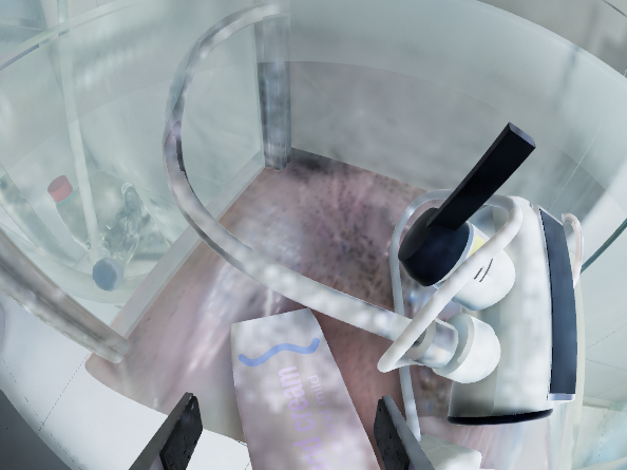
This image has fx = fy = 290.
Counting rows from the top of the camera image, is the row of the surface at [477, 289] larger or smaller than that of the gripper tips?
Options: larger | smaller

smaller

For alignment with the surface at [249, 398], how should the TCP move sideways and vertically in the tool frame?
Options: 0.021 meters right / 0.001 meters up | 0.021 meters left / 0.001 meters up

0.021 meters left / 0.001 meters up

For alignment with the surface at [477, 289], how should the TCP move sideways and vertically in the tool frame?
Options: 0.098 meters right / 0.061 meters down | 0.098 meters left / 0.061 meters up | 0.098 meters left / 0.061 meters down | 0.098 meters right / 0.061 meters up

0.098 meters right / 0.061 meters up

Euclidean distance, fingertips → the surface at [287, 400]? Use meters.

0.014 meters.

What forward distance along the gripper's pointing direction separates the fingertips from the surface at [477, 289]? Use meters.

0.012 meters.

